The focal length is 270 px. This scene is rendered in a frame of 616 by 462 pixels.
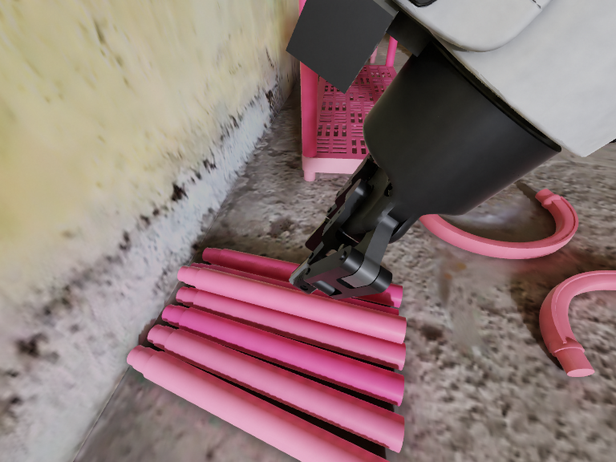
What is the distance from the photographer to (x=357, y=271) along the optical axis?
124 millimetres

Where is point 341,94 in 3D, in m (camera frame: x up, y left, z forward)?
(0.341, -0.082, 0.681)

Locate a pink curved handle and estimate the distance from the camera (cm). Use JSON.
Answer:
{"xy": [569, 349], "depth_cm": 25.5}

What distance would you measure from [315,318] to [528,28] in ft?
0.799

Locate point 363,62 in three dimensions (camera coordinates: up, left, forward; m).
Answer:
(0.055, -0.018, 0.089)

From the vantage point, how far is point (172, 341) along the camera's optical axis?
10.11 inches

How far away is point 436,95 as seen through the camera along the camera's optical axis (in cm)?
10.3

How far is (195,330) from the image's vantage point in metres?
0.270

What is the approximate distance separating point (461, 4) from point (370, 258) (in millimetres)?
94

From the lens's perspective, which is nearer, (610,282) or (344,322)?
(344,322)

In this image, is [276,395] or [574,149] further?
[276,395]

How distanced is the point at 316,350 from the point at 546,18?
251 mm

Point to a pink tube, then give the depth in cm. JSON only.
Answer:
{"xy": [293, 326], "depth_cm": 26.8}

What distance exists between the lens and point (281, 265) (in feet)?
1.059

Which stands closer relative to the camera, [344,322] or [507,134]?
[507,134]

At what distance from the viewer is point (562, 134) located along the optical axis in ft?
0.290

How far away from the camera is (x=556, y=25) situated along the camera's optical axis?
74 mm

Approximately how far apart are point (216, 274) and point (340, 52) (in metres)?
0.256

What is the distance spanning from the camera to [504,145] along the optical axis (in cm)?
10.0
